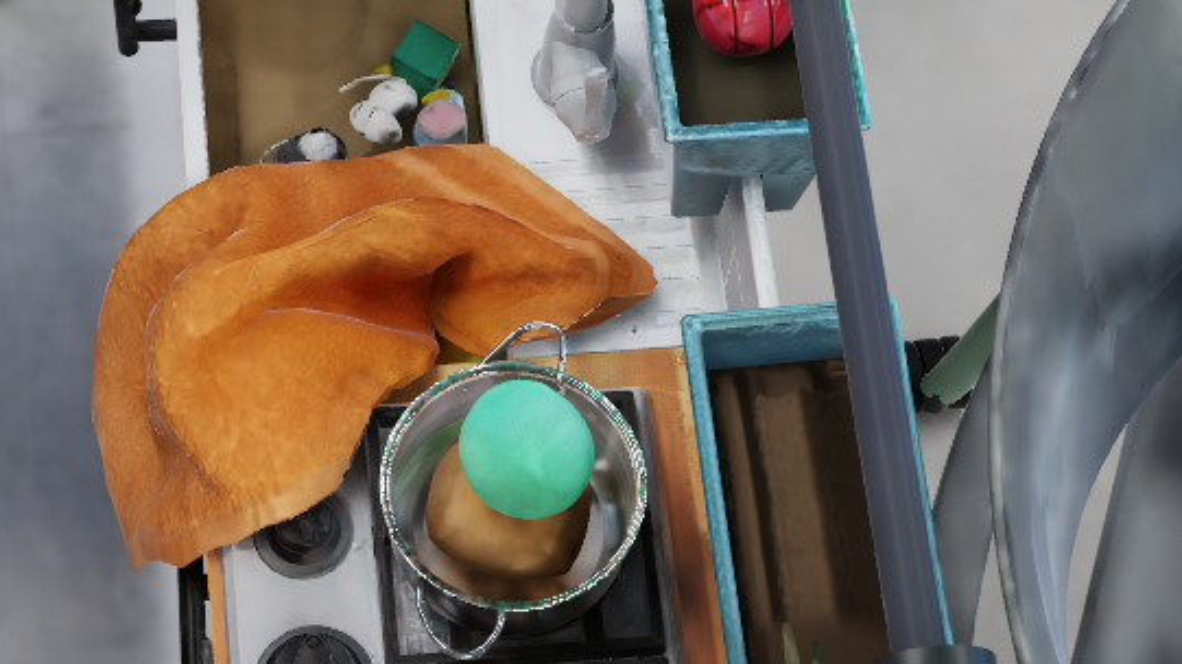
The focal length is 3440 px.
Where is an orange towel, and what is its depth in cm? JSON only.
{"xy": [254, 261], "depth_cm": 175.3}
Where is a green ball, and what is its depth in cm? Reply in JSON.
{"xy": [527, 444], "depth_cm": 157.9}
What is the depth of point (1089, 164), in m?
1.65
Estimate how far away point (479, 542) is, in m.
1.64
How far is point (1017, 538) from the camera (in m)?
1.54
